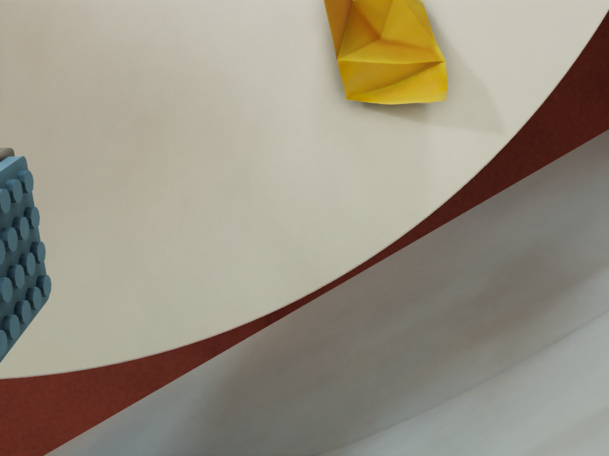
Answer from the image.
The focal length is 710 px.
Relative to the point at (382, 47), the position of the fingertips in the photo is lower.
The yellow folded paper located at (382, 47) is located 10.3 inches from the end effector's fingertips.
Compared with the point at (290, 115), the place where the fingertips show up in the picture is lower.
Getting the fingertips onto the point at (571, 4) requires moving 5.4 inches right, 0.5 inches up and 11.3 inches forward.
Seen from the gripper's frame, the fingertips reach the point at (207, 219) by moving 2.3 inches left, 3.8 inches down and 10.0 inches forward.
